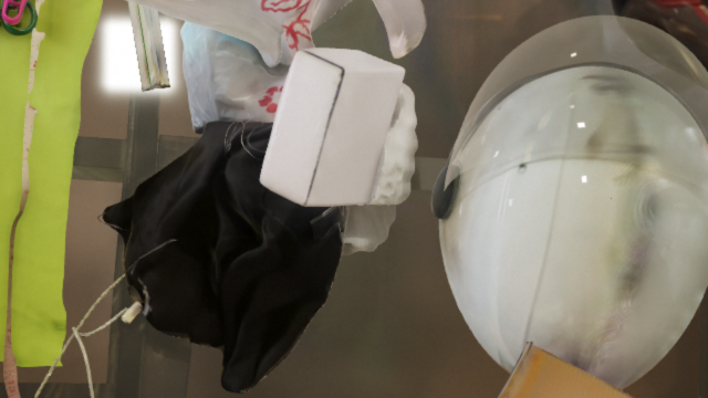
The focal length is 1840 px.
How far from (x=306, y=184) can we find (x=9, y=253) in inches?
11.68

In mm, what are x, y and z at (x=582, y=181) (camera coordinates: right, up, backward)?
(182, 14, -1466)

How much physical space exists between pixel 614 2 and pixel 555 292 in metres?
0.291

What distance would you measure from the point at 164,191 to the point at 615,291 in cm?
40.7

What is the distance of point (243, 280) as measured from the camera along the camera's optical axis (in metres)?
1.587

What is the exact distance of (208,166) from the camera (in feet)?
5.169

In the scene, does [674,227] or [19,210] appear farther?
[19,210]

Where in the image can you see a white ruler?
(147, 39)

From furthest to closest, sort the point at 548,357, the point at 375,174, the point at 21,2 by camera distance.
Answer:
the point at 21,2
the point at 375,174
the point at 548,357

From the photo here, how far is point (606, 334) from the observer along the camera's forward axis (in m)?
1.487

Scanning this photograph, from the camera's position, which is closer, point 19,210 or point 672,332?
point 672,332

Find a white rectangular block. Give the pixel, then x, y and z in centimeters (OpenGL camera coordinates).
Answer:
(313, 163), at (-3.3, 2.9, -149.9)

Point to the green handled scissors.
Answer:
[30, 8]

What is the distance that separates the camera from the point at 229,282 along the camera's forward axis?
1596 millimetres

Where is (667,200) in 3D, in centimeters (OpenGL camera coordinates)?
(25.1, -0.1, -147.5)

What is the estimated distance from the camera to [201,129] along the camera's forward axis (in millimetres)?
1640

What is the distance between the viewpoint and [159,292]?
162.4 cm

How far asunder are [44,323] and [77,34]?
0.264 metres

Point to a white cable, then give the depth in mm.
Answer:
(128,315), 1628 mm

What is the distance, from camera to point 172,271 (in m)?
1.616

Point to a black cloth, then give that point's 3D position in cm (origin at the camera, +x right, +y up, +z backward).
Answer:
(184,229), at (-14.7, -2.6, -160.1)

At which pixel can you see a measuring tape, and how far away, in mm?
(12,362), 1611 mm

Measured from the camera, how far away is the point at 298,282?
1.596 metres
